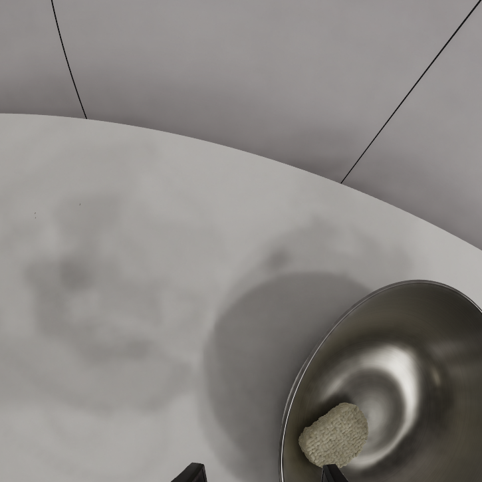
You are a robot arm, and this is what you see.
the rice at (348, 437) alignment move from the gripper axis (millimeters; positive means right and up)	(65, -50)
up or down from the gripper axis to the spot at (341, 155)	up
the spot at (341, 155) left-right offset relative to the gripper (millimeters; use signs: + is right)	84
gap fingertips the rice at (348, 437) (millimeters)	133
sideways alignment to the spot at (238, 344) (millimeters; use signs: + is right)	-28
